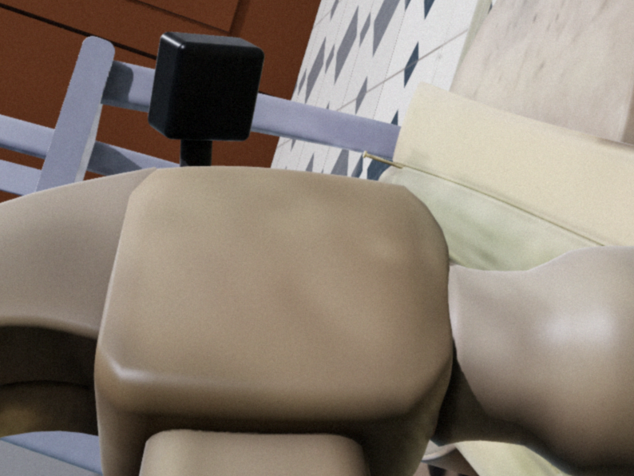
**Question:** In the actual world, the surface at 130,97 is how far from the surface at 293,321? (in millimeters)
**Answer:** approx. 1210 mm

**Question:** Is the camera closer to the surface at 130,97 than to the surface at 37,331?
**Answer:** no

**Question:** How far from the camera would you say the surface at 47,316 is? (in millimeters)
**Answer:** approx. 126 mm

